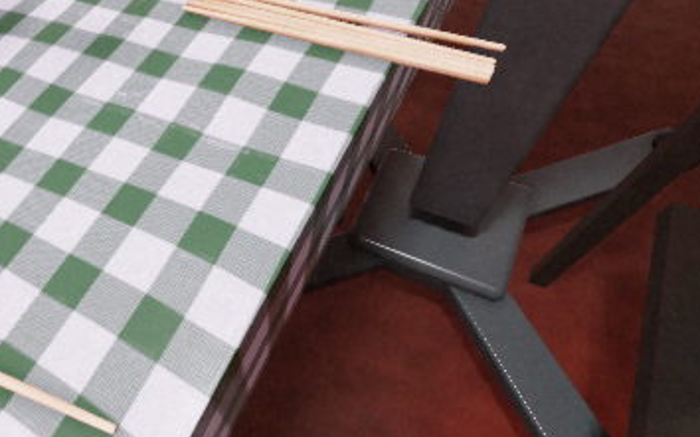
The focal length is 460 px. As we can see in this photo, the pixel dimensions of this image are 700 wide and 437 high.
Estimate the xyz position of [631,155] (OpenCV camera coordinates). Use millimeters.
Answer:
(502, -132, 1147)

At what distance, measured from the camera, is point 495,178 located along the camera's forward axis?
800mm

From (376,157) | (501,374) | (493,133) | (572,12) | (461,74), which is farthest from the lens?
(376,157)

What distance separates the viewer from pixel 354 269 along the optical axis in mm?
937

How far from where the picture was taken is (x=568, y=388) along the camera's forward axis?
88.3 centimetres

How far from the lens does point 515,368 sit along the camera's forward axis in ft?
2.907

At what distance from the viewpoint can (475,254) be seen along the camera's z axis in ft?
3.142

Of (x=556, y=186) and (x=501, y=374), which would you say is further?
(x=556, y=186)

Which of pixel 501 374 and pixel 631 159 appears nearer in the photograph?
pixel 501 374

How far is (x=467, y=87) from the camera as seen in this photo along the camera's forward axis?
0.673 metres

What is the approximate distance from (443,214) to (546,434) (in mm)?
360

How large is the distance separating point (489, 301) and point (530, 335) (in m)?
0.076

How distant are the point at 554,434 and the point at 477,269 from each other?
0.862ft

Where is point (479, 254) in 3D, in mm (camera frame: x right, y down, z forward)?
(199, 60, 959)

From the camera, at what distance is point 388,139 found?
3.648ft

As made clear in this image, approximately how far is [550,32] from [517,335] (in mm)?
517

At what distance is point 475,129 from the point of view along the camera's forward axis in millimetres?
729
